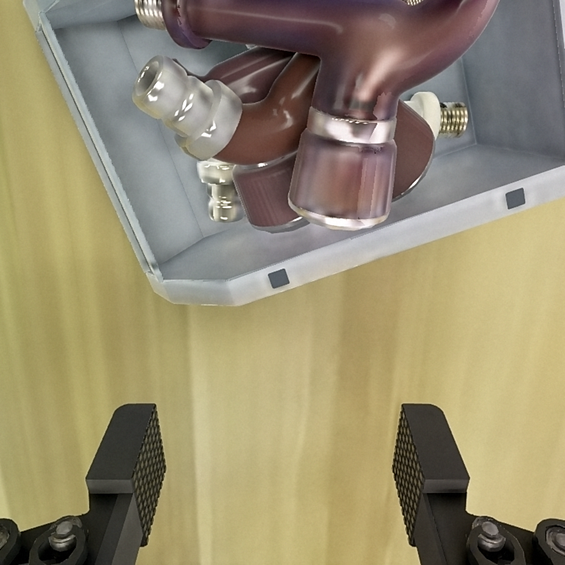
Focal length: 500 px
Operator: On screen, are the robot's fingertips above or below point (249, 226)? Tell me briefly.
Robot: The robot's fingertips appear below point (249, 226) in the picture.
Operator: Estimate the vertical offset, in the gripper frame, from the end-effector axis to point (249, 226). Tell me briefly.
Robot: It's 0.6 inches down.
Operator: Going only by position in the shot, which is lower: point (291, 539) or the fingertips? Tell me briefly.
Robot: Point (291, 539) is lower in the shot.
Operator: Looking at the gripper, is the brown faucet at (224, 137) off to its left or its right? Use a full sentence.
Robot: The brown faucet at (224, 137) is positioned to the gripper's left.
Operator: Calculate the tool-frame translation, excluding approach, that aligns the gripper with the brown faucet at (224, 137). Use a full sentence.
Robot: Move the gripper 0.7 inches to the left and 1.6 inches up.
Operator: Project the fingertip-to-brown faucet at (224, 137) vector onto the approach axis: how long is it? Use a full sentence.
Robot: Counting only the direction the gripper points, the brown faucet at (224, 137) is ahead of the jaw tips by 3.4 inches.
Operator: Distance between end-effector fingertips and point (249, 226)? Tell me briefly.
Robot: The distance separating point (249, 226) from the fingertips is 6.0 inches.
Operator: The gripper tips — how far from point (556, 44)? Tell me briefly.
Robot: The distance separating point (556, 44) from the fingertips is 6.2 inches.
